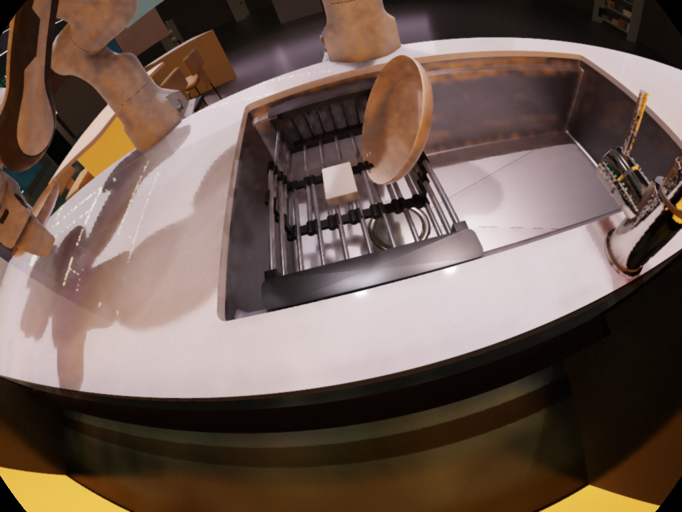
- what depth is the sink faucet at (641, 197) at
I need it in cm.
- 12.2 centimetres
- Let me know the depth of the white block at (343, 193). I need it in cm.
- 38.3 centimetres
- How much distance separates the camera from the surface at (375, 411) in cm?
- 11.5 centimetres
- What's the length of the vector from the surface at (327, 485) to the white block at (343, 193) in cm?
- 34.1 centimetres
